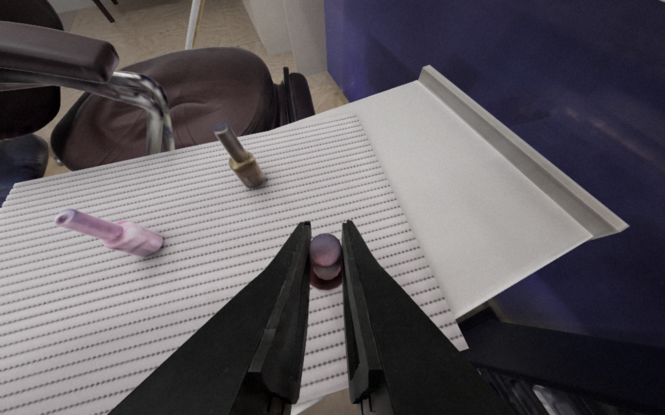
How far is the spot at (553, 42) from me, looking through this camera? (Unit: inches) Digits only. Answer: 15.9
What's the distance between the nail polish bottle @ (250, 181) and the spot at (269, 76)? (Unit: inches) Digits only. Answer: 18.2
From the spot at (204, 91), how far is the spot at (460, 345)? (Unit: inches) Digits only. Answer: 26.4
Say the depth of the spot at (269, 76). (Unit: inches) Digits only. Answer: 21.2
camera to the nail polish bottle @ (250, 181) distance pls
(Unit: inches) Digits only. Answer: 8.7
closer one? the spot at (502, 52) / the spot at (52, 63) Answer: spot at (52, 63)
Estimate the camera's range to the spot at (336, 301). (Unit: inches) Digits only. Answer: 7.0
